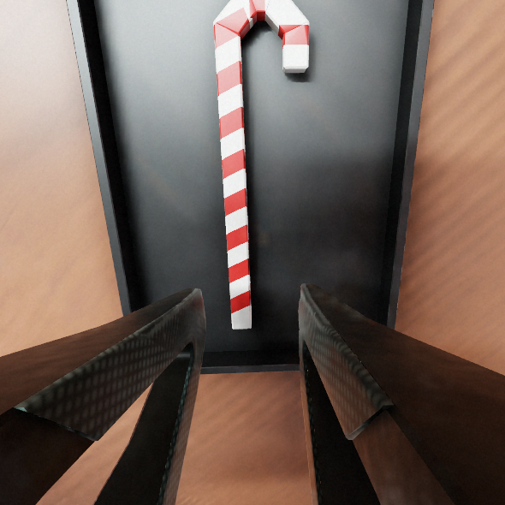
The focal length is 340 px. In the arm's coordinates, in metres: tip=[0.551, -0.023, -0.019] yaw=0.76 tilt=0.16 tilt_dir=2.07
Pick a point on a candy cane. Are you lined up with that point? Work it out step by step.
Candy cane: at (265, 3)
Where the gripper would land: (252, 269)
Gap right in the image ≈ 0.005 m
Gap up in the image ≈ 0.073 m
Image right, in the arm's axes = (cos(yaw), sin(yaw)) = (cos(0.76), sin(0.76)) = (0.725, 0.689)
Image up, in the arm's axes = (-sin(yaw), cos(yaw)) = (-0.689, 0.725)
Move = gap right · image right + gap up · image up = 0.005 · (0.725, 0.689) + 0.073 · (-0.689, 0.725) = (-0.047, 0.056) m
Goal = tip + move = (0.551, -0.023) + (-0.047, 0.056) = (0.504, 0.033) m
Distance to move = √((-0.047)² + 0.056²) = 0.073 m
Lined up (within 0.02 m)? 0.073 ≥ 0.02, so no
